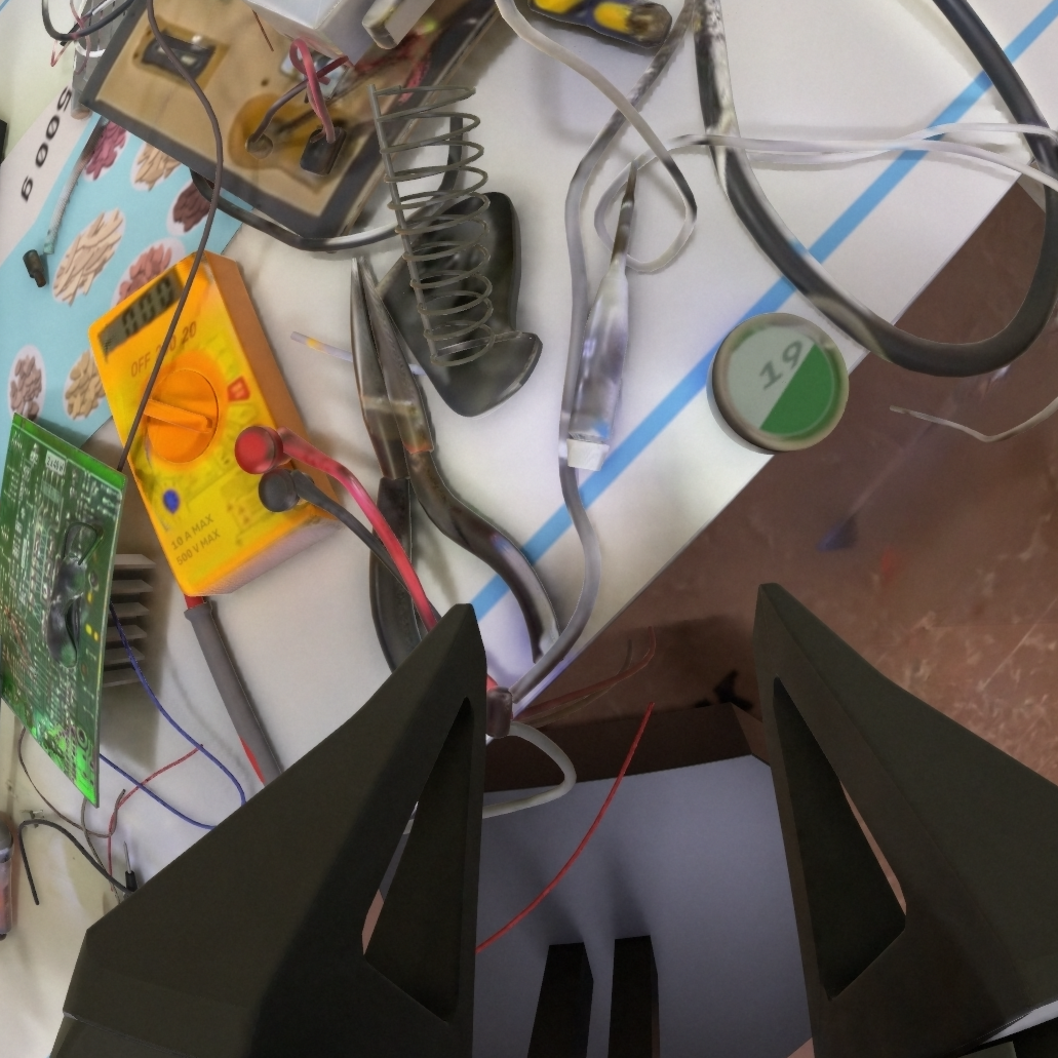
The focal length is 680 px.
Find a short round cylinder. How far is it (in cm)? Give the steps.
Position in the image: (795, 385)
Opposite edges: (727, 335), (827, 434)
Apparent span = sqrt((827 - 727)**2 + (434 - 335)**2) = 141 px
Real span ~ 4.9 cm
Distance = focal length * real span / apparent span = 680 * 4.9 / 141 = 23.6 cm
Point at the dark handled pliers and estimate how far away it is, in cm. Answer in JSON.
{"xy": [401, 455], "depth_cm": 25.2}
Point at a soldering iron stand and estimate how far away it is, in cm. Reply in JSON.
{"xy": [478, 257], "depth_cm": 24.4}
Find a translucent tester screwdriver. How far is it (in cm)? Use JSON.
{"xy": [604, 361], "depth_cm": 23.8}
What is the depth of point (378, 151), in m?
0.24
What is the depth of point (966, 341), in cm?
100.3
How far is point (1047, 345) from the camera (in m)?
0.99
